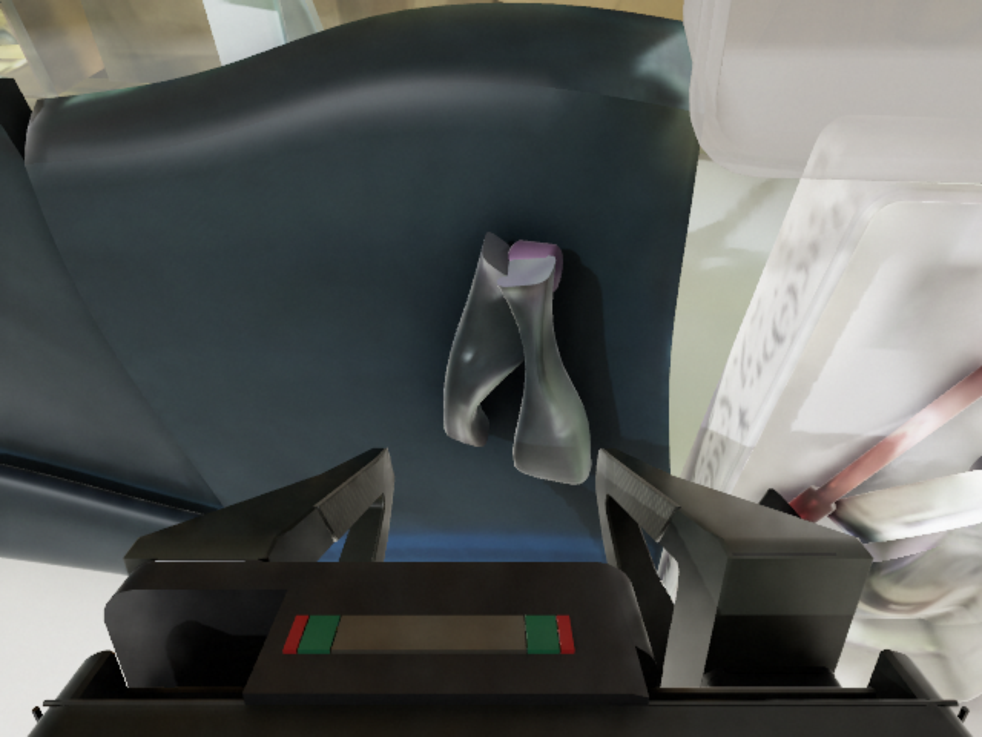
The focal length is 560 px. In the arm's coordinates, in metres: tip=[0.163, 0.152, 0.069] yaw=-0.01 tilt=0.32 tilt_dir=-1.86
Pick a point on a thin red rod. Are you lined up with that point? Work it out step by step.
Thin red rod: at (956, 401)
Where the gripper would land: (505, 365)
Error right in the picture ≈ 0.162 m
Error up in the picture ≈ -0.016 m
Picture right, in the arm's axes = (cos(yaw), sin(yaw)) = (cos(-0.01), sin(-0.01)) = (1.000, -0.010)
Picture up, in the arm's axes = (-sin(yaw), cos(yaw)) = (0.010, 1.000)
Move = error right * picture right + error up * picture up = 0.162 * (1.000, -0.010) + (-0.016) * (0.010, 1.000) = (0.162, -0.018) m
New position = tip + move = (0.163, 0.152) + (0.162, -0.018) = (0.325, 0.134) m
Distance to move = sqrt(0.162^2 + (-0.018)^2) = 0.163 m
Lined up (within 0.02 m)? 0.163 >= 0.02, so no
